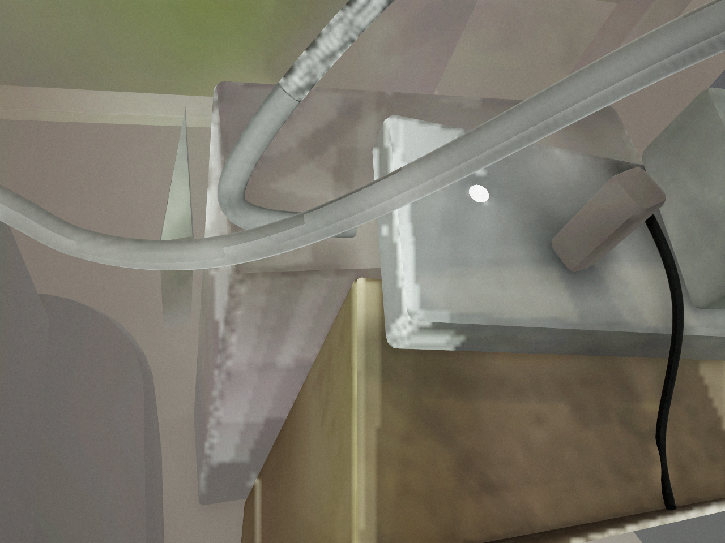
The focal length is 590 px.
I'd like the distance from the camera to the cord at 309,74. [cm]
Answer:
around 18.0 cm
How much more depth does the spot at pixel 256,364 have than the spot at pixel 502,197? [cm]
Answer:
around 6.3 cm
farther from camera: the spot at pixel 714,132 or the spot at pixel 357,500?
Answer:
the spot at pixel 714,132
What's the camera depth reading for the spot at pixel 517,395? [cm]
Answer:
around 21.6 cm
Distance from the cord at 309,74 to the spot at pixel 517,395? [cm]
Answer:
around 13.3 cm
